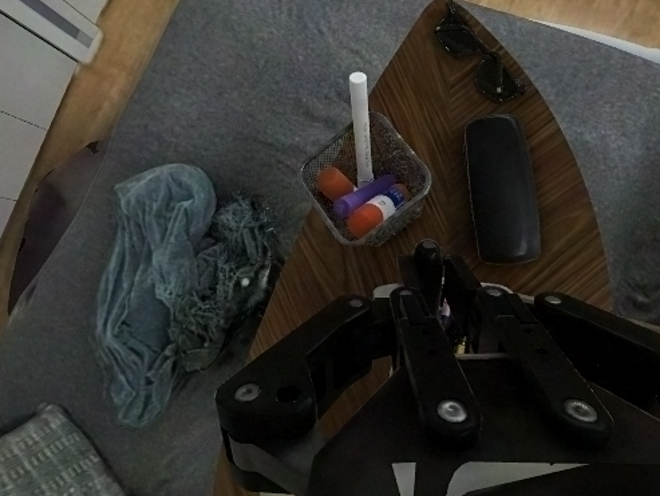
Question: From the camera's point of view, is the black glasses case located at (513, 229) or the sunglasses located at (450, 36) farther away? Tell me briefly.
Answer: The sunglasses, by depth.

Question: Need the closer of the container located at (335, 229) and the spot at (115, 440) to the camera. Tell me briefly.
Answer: The container located at (335, 229) is closest.

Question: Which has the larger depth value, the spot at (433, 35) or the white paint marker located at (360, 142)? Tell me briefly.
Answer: The spot at (433, 35) is more distant.

